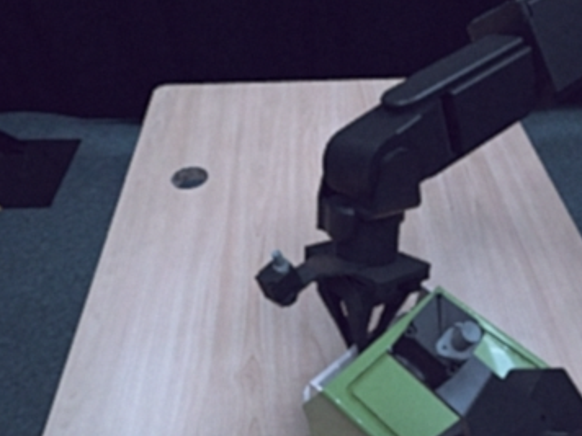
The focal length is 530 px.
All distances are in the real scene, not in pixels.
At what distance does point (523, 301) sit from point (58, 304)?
1199 millimetres

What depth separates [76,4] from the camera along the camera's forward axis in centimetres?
178.5

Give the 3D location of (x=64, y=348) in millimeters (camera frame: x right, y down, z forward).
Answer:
(-506, 302, 1343)

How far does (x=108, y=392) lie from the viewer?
1.817 ft

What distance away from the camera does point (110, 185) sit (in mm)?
1762

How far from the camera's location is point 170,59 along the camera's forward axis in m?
1.877

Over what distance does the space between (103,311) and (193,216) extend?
0.535ft

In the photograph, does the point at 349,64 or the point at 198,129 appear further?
the point at 349,64

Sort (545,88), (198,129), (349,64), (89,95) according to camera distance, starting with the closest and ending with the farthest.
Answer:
(545,88)
(198,129)
(349,64)
(89,95)

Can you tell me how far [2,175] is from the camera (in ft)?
5.953

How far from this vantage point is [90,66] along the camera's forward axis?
6.251 feet

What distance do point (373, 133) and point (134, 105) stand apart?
1701 mm

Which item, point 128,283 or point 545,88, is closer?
point 545,88

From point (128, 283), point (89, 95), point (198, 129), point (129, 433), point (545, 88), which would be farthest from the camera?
point (89, 95)

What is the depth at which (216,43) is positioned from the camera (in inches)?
71.57

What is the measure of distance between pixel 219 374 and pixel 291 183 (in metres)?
0.299

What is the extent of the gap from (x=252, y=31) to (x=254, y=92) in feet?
3.045

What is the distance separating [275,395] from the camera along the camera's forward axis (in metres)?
0.531

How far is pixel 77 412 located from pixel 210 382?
0.120 meters

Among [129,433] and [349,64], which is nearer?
[129,433]

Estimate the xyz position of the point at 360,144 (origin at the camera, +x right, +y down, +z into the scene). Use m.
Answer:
(0.057, -0.058, 0.417)

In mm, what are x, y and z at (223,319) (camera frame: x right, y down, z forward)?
(-69, 111, 603)

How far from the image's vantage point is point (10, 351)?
4.433ft
